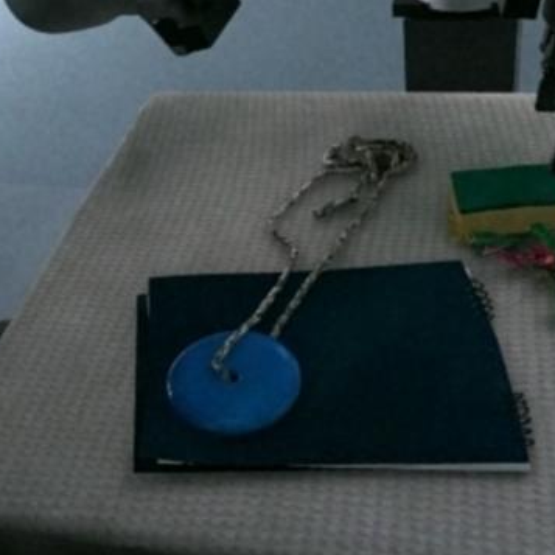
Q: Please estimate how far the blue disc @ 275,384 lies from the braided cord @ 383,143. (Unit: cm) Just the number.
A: 34.6
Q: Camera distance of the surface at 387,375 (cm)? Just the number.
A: 66.6
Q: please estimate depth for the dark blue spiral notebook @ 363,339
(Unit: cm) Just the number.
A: 69.8
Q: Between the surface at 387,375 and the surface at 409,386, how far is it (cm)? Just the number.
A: 2.0
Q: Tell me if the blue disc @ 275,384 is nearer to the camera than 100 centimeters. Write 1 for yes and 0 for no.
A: 1
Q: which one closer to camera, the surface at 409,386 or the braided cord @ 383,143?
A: surface at 409,386
